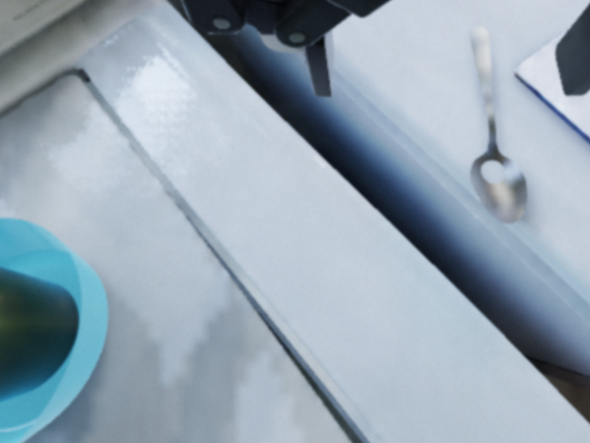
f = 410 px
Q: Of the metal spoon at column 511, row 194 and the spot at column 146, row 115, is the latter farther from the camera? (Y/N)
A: Y
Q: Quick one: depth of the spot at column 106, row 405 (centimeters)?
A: 28.1
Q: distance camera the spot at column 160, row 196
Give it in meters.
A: 0.306
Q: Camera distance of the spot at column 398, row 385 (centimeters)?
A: 25.8
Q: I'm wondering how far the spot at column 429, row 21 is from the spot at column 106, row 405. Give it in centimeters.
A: 32.6
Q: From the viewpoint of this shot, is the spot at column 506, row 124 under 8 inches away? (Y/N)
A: N
